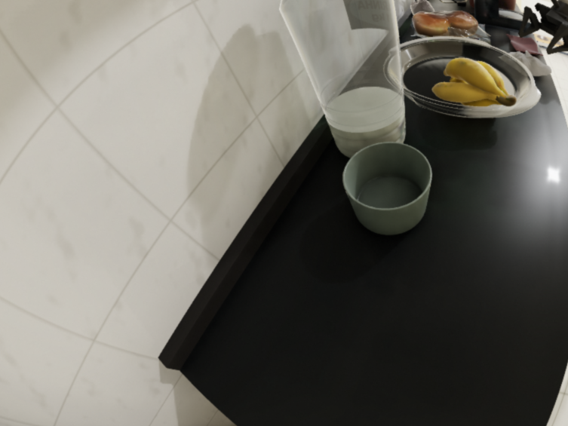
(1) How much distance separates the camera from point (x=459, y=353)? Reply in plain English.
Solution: Approximately 192mm.
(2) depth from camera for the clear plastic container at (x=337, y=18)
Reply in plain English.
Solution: Approximately 199mm.
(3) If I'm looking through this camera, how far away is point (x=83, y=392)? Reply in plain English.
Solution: Maybe 200mm.
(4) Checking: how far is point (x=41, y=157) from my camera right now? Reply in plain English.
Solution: I'd estimate 145mm.
